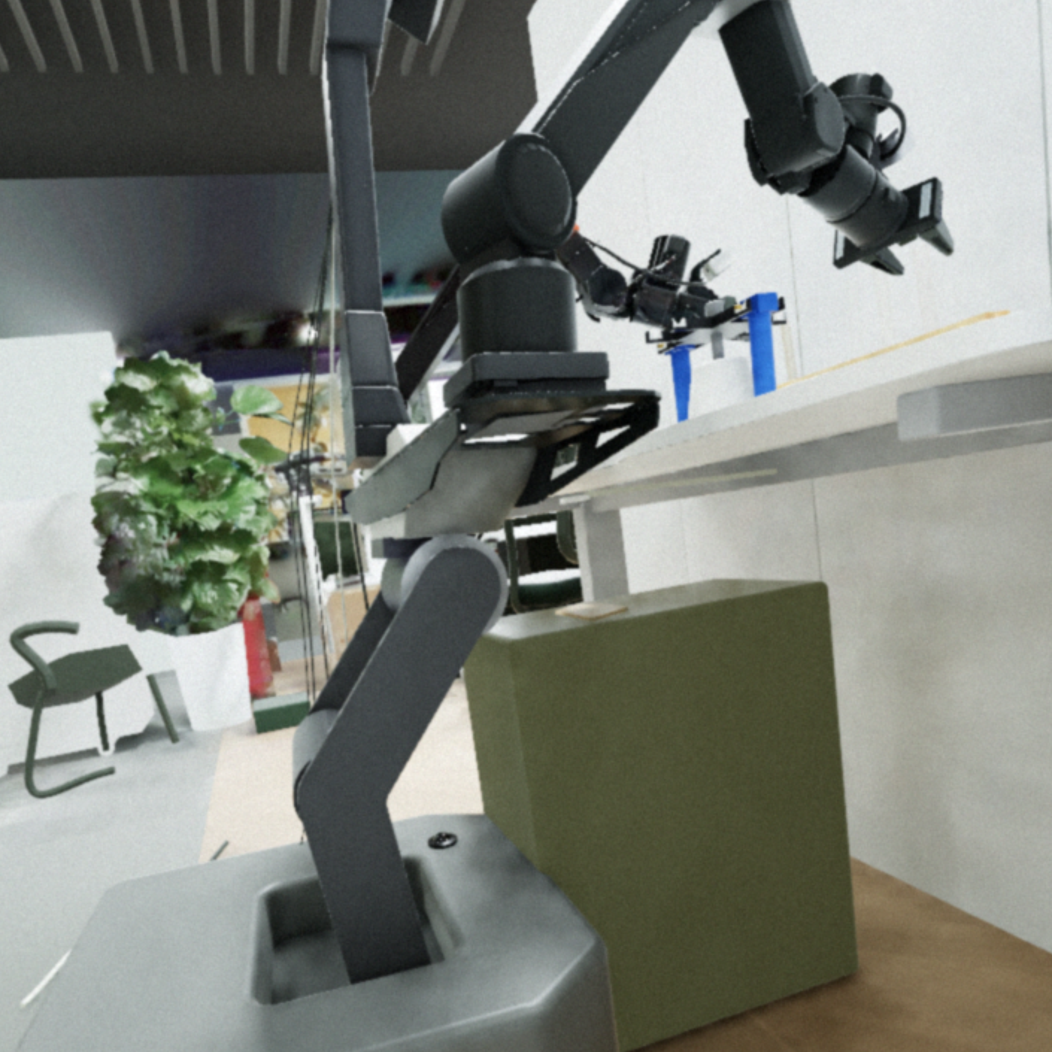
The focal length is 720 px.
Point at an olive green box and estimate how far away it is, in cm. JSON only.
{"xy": [614, 749], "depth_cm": 88.8}
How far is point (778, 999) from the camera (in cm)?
99.3
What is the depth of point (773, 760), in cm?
94.9
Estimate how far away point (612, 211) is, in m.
1.682
